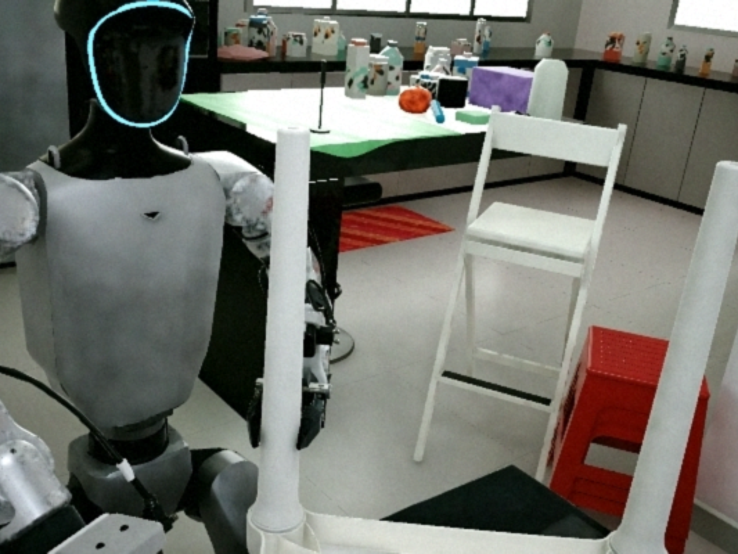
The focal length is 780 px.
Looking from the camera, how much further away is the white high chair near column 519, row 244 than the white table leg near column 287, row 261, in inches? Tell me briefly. 55.9 inches.
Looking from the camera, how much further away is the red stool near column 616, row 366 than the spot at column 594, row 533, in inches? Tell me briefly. 41.3 inches.
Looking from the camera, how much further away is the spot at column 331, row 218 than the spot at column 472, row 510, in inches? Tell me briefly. 48.4 inches.
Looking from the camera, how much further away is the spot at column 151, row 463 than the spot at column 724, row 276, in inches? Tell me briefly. 10.0 inches.
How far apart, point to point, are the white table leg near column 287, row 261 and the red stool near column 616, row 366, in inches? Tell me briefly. Just about 56.5 inches.
